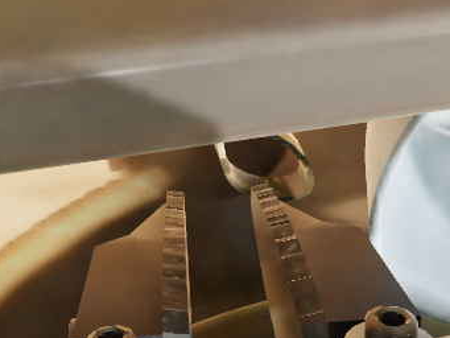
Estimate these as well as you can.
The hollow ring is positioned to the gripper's right.
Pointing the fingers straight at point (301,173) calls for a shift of 2.0 cm to the right and 0.4 cm up.
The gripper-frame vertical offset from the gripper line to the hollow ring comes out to 0.5 cm up.
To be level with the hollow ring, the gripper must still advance 1.0 cm.
